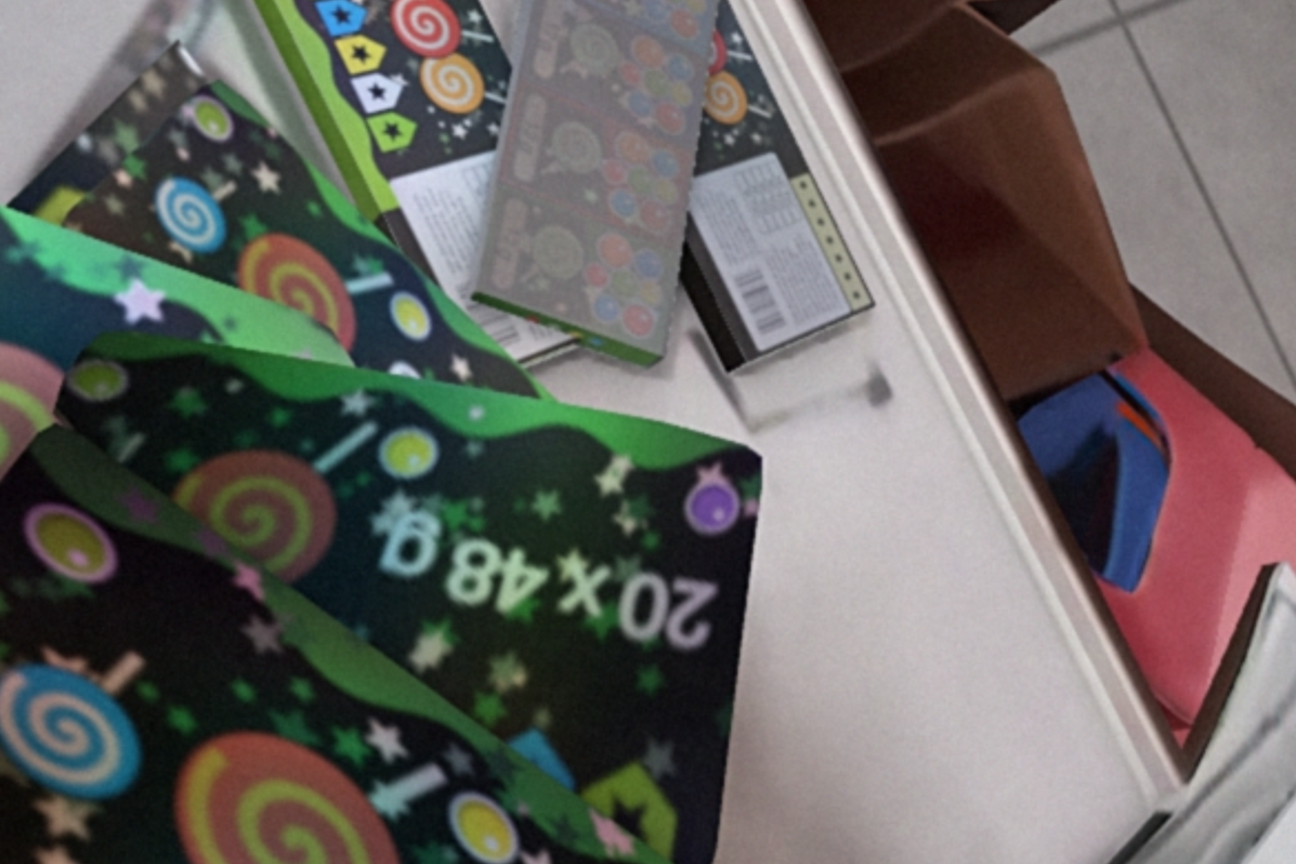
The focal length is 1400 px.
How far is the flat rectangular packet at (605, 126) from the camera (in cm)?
59.6
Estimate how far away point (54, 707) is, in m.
0.261
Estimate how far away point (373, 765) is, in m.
0.301
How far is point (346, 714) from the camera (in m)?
0.305
